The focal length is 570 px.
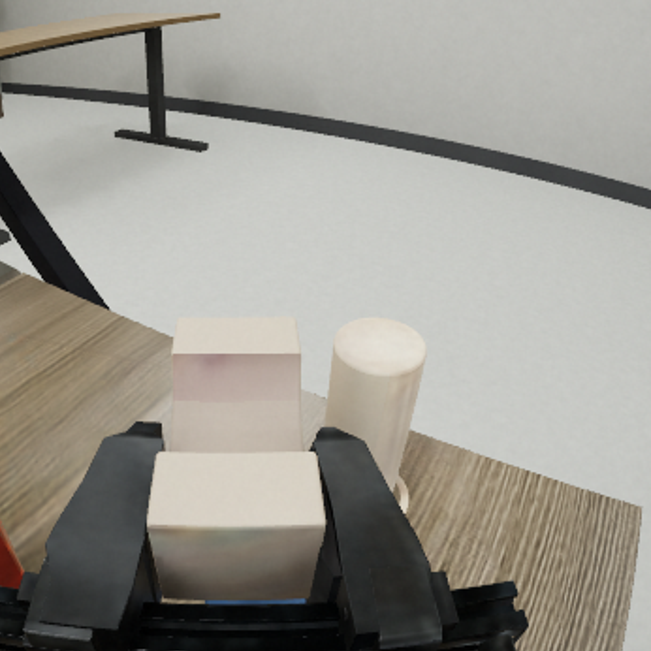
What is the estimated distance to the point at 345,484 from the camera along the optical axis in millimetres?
106

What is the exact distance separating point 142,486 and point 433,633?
5.7 cm

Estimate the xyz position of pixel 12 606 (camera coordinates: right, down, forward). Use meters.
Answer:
(-0.053, 0.052, 0.083)

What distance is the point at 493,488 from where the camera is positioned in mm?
246

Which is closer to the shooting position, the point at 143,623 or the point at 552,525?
the point at 143,623

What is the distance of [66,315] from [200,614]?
0.936 ft

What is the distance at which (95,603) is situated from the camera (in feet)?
0.250

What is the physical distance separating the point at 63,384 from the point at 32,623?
0.746ft

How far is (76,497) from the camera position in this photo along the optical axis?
9.4cm

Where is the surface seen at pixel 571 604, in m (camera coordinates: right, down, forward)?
(0.099, 0.110, 0.195)

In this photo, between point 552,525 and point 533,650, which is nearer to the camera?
point 533,650

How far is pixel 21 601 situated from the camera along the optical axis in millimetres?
81

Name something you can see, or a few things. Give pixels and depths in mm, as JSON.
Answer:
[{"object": "wooden arch block", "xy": [206, 512], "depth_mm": 89}]

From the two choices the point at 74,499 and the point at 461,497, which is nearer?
the point at 74,499

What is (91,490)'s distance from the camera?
0.097 meters

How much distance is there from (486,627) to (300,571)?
3.5 centimetres

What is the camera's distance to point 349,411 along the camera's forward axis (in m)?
0.178

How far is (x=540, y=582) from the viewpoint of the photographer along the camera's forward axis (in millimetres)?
205
